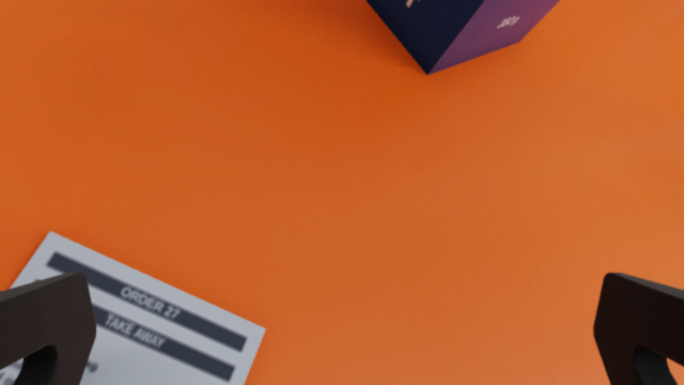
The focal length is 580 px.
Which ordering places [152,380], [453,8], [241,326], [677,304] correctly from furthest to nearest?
1. [453,8]
2. [241,326]
3. [152,380]
4. [677,304]

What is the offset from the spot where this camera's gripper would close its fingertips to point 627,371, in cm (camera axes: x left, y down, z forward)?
(-4.8, 1.0, -1.2)

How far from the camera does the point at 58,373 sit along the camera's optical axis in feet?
0.319

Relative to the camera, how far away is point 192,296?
0.662 ft

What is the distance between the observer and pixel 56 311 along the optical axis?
0.096m

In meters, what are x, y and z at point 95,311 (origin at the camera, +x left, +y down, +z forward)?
(0.079, 0.038, 0.185)

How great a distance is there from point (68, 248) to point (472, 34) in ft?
0.768

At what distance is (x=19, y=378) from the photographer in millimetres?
96

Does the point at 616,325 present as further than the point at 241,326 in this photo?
No

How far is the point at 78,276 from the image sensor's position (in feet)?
0.343

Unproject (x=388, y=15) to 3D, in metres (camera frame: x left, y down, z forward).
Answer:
(-0.027, -0.103, 0.336)

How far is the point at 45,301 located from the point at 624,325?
0.097 meters

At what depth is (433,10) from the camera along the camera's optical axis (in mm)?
309

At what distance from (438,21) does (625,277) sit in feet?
0.772

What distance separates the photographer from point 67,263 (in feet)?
0.622

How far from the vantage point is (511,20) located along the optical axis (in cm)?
34.4

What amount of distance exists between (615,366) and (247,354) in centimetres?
12.9

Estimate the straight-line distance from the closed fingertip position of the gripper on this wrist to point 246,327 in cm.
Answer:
10.4

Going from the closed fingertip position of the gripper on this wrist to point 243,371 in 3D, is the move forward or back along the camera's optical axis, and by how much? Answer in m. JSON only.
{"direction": "forward", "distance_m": 0.085}

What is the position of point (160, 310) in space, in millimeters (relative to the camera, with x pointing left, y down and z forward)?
(61, 40, 195)

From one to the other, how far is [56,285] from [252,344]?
11.4 cm

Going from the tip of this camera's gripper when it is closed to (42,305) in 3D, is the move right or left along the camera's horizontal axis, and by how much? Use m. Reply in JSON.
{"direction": "left", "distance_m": 0.048}

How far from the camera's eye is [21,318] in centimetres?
8.7

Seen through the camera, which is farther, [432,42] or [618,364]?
[432,42]

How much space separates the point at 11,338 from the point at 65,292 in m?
0.016

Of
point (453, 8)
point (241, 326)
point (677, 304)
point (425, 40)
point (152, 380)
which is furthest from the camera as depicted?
point (425, 40)
